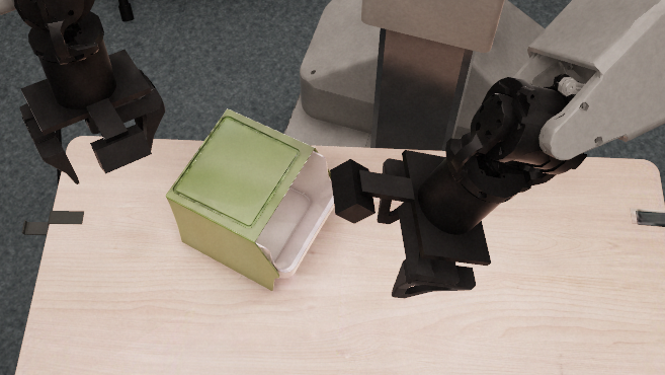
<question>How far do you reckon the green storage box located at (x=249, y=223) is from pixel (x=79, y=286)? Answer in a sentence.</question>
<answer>In the real scene, the green storage box located at (x=249, y=223) and pixel (x=79, y=286) are separated by 0.257 meters, point to point.</answer>
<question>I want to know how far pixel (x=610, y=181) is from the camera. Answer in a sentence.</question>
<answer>From where the picture was taken, pixel (x=610, y=181) is about 1.118 meters away.</answer>
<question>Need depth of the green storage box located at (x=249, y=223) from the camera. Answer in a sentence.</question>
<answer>In this image, the depth of the green storage box located at (x=249, y=223) is roughly 0.947 meters.</answer>
